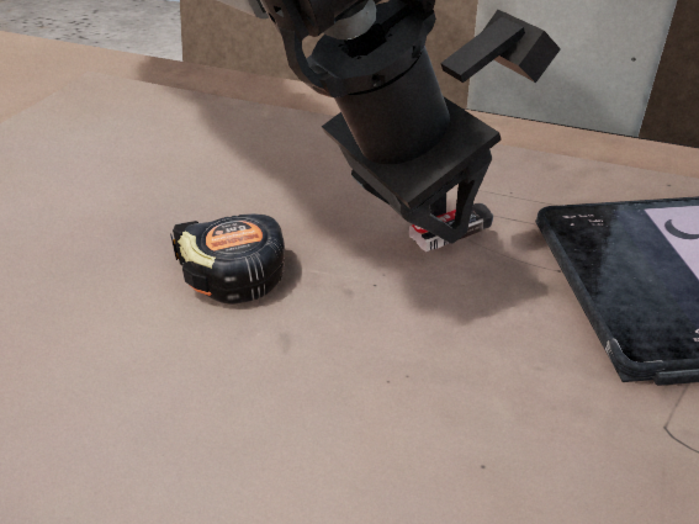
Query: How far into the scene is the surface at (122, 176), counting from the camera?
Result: Around 576 mm.
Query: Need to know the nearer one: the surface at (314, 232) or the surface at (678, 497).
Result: The surface at (678, 497).
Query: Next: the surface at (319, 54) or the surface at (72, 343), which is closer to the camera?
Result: It's the surface at (319, 54).
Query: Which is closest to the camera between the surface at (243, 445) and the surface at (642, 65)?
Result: I'd say the surface at (243, 445).
